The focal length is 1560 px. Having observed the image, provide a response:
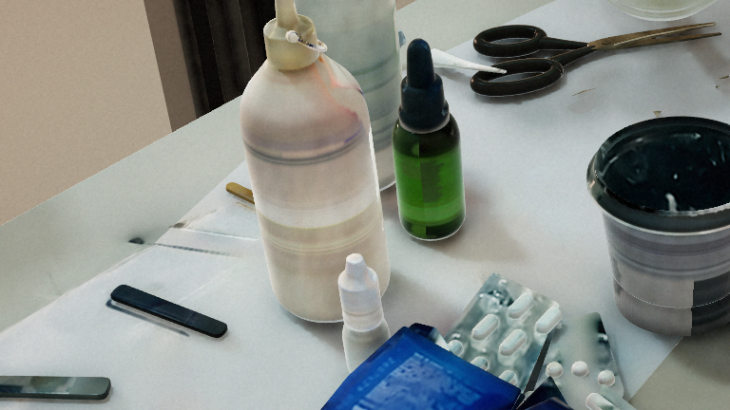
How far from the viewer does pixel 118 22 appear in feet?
8.344

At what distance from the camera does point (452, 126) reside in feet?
2.627

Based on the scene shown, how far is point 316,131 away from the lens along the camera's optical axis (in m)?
0.717

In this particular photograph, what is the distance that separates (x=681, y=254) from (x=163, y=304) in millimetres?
268

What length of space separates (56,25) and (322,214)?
1901 mm

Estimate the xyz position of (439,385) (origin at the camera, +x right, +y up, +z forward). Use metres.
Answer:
(0.033, -0.081, 0.698)

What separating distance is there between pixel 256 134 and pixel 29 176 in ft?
5.101

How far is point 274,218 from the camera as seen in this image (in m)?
0.753

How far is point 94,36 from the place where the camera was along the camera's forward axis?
2515 mm

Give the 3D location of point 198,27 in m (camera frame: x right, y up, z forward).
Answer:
(-0.153, 0.163, 1.430)

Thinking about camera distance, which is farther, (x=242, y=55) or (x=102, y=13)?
(x=102, y=13)

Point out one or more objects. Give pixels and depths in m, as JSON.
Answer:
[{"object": "green dropper bottle", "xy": [432, 165], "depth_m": 0.800}, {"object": "black handled scissors", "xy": [477, 83], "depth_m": 0.930}, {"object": "white squeeze bottle", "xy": [296, 132], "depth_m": 0.717}, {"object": "white plastic utensil", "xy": [447, 61], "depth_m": 0.951}, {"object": "dark glossy bar", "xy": [76, 385], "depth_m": 0.766}]

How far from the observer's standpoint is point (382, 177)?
86.3 cm

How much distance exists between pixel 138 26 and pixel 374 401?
191.0 centimetres

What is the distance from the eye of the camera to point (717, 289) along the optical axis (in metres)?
0.738

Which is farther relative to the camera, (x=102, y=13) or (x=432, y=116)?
(x=102, y=13)

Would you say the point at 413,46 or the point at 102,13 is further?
the point at 102,13

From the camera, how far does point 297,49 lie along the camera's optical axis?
710 mm
